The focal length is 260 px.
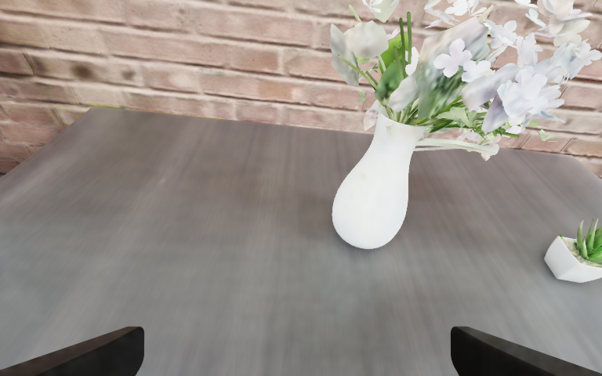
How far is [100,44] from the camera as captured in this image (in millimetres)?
541

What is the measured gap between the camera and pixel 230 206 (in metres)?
0.445

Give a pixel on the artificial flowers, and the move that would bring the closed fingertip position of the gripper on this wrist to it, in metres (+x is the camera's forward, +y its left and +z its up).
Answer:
(442, 65), offset (0.120, -0.106, 0.136)

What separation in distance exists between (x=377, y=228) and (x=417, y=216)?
163 mm

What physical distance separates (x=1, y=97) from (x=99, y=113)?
24.4 cm

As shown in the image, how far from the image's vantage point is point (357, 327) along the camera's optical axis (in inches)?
12.45

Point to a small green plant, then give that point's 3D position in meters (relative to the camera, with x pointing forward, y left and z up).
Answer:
(581, 266), at (0.364, -0.389, -0.109)

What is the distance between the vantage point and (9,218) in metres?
0.383

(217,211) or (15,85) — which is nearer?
(217,211)

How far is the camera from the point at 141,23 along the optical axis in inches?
20.33

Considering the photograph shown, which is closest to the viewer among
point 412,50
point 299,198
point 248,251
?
point 412,50

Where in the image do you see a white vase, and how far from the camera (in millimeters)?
[378,214], 339 millimeters

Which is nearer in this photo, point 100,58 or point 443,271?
point 443,271

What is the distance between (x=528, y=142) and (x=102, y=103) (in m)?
1.068

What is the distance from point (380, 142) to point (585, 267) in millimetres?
347

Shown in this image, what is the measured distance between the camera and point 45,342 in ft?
0.897

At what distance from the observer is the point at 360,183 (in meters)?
0.339

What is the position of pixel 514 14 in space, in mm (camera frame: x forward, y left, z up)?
(500, -407, 331)

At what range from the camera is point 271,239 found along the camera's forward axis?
40.2cm

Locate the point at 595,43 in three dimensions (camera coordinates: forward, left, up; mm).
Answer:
(530, -595, 292)
